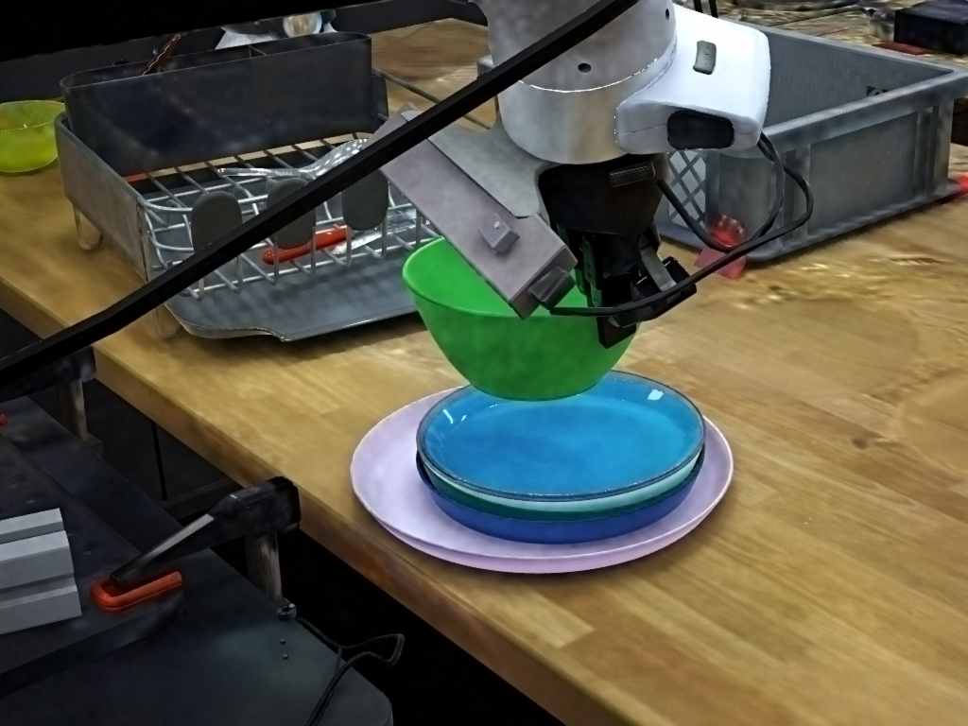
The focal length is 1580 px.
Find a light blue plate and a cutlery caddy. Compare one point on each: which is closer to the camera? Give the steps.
Light blue plate: pixel (621, 499), depth ≈ 93.5 cm
Cutlery caddy: pixel (286, 75), depth ≈ 150.4 cm
Compare the depths: 93.5 < 150.4
Closer to the camera: light blue plate
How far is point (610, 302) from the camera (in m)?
0.871
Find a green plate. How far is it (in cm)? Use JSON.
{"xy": [534, 513], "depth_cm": 93.3}
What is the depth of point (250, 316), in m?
1.249
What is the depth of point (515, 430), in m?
1.035
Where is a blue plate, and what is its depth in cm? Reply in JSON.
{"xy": [525, 530], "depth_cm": 94.2}
